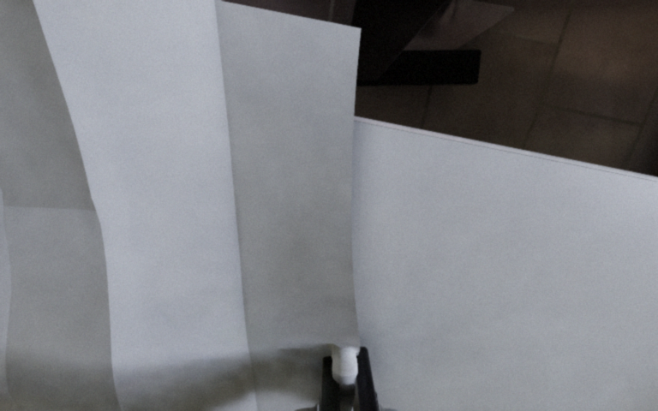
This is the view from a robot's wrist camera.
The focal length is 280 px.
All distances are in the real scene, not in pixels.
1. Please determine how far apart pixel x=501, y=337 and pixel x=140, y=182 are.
162 millimeters
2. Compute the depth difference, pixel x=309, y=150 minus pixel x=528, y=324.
-36 millimeters
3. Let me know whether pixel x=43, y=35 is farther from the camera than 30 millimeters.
yep
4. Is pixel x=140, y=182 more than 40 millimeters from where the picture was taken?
yep
